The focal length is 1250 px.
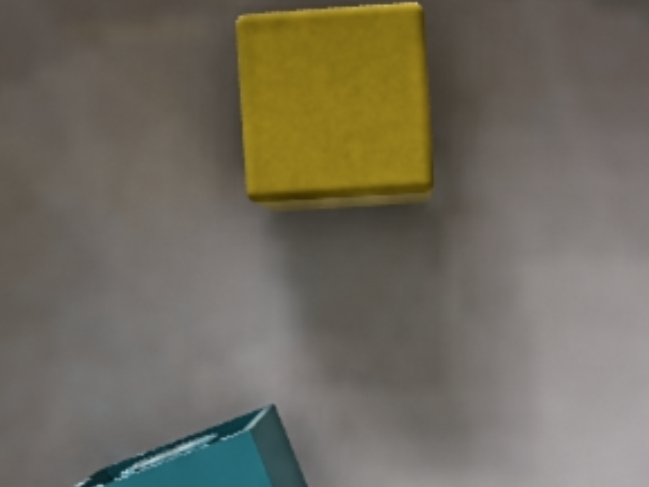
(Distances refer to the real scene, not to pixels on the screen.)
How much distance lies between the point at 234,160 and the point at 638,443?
0.081 metres

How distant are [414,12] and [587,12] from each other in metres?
0.038

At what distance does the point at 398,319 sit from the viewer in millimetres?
204

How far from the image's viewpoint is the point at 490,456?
0.663ft

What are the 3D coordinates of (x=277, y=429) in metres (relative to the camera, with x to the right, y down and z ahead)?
(-0.007, 0.030, 0.198)

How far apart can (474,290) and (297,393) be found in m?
0.034

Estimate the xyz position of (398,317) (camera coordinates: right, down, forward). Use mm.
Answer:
(12, 12, 204)

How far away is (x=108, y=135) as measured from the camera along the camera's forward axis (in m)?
0.210

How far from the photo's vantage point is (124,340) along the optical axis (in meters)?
0.209

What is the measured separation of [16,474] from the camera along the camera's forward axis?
0.210 meters

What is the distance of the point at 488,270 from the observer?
203mm

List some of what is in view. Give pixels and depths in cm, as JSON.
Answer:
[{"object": "small yellow toy block", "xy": [324, 84], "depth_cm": 18.2}]

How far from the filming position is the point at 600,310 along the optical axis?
202 millimetres

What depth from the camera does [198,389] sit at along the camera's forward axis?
0.207 m
